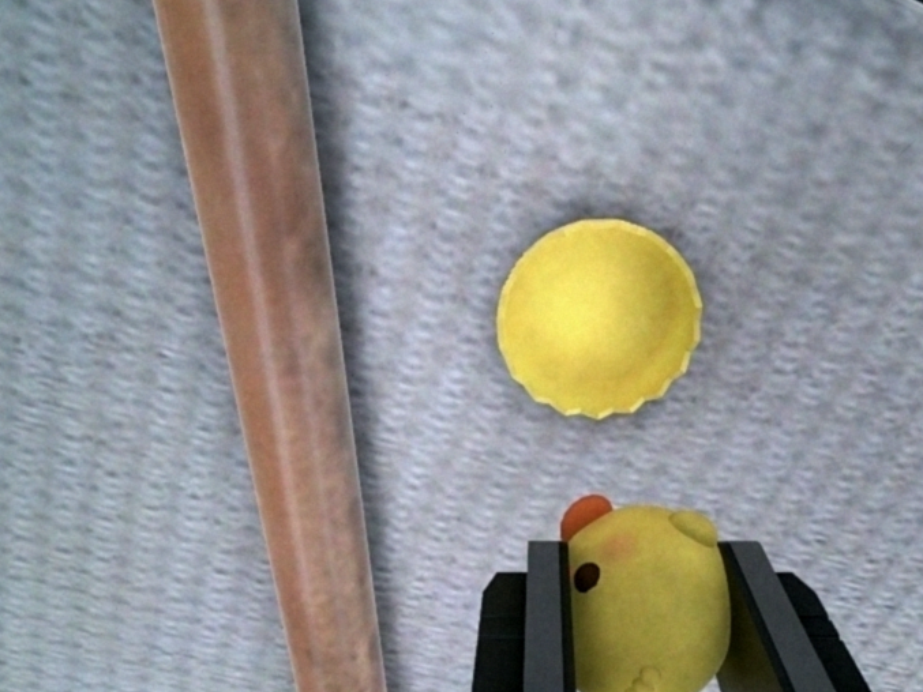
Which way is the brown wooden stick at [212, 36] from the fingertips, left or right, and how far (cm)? left: 8 centimeters
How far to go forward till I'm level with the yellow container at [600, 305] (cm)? around 8 centimeters
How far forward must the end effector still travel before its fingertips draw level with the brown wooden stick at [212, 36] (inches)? around 2 inches
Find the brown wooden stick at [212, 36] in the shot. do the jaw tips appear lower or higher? lower
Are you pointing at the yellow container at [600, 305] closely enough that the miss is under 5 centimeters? yes
